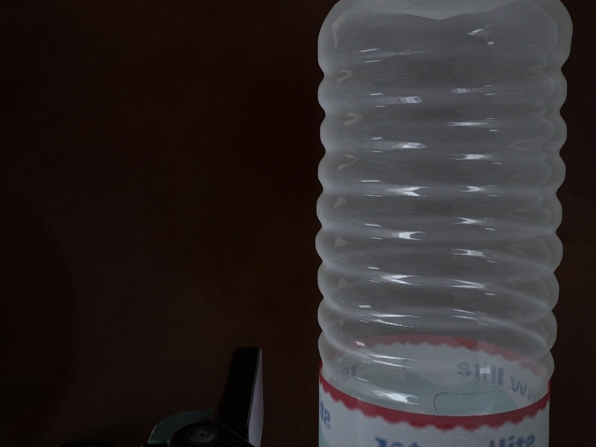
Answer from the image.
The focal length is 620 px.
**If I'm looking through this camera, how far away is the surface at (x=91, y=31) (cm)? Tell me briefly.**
Looks like 19.4 centimetres.

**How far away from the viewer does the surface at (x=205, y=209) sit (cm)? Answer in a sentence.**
It's 20.0 centimetres away.

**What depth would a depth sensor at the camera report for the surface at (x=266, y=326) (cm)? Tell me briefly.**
Approximately 20.4 centimetres.

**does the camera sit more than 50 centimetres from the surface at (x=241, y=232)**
nope

